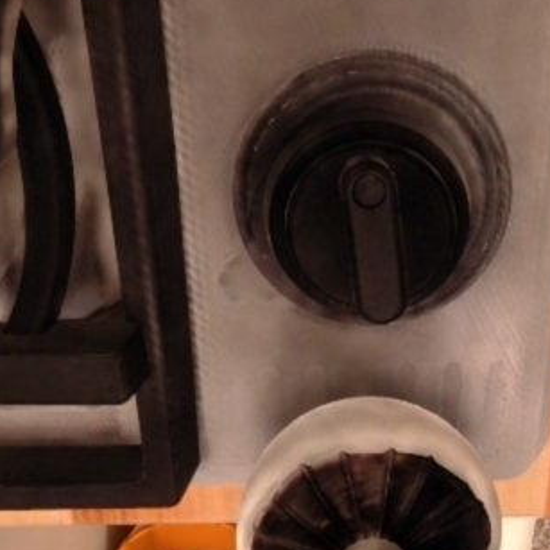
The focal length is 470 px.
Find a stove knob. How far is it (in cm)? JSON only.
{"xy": [396, 217], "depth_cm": 6.2}
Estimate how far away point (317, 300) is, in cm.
7.8
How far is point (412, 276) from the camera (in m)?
0.072
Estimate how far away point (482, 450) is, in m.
0.099
